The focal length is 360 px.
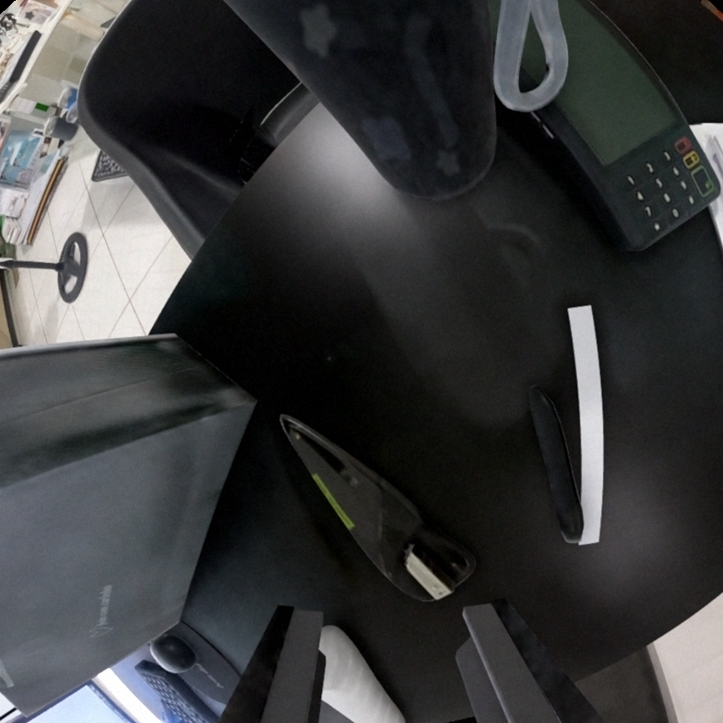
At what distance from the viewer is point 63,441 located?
116mm

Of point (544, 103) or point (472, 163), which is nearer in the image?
point (544, 103)

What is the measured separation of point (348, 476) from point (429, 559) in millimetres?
73

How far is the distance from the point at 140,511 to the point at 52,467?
0.084 meters

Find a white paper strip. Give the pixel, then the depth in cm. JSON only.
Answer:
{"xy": [594, 466], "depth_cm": 16.4}

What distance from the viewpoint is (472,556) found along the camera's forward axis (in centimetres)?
19.0

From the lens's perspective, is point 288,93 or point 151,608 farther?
point 288,93

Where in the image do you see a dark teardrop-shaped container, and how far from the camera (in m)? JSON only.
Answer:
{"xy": [382, 510], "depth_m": 0.202}

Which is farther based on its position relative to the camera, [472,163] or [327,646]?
[327,646]

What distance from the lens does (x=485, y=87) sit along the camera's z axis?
98 mm

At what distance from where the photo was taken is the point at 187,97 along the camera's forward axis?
18.34 inches

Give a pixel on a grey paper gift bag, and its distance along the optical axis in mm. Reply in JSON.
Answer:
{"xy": [47, 530], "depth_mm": 104}

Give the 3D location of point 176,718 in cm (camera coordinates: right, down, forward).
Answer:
(-39.8, 74.2, 40.4)

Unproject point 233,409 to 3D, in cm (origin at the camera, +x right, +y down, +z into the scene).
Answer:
(-8.0, 2.9, 21.1)

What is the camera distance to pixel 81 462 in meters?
0.113

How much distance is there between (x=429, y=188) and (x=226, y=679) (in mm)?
555

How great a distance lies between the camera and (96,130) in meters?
0.377

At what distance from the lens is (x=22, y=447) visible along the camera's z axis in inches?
3.91

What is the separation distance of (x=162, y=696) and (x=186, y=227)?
0.786 m

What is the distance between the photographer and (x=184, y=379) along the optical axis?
0.212 m
